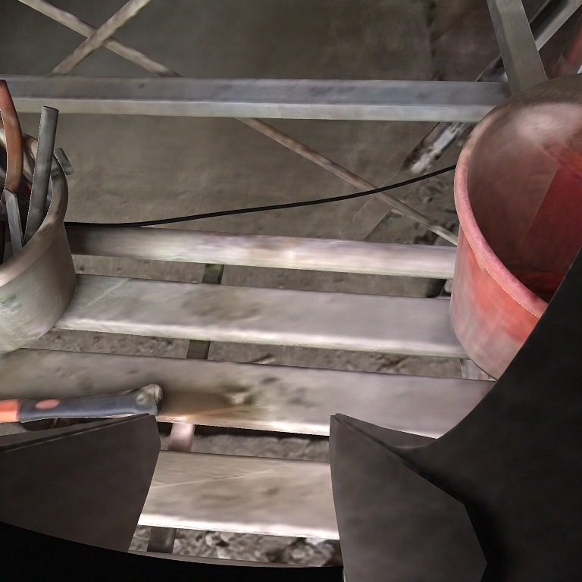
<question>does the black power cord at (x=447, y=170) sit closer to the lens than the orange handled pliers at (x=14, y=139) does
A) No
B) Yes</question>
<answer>A</answer>
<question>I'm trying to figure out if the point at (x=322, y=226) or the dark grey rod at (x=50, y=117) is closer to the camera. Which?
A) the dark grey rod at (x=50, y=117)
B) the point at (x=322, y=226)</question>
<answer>A</answer>
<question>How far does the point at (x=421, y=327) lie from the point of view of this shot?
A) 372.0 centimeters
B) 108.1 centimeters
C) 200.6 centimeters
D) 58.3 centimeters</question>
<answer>D</answer>
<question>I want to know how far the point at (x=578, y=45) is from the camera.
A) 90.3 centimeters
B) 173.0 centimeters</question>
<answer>A</answer>
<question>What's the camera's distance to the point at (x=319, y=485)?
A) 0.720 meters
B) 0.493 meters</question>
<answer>B</answer>
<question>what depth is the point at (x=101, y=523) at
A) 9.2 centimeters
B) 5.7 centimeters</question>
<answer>A</answer>
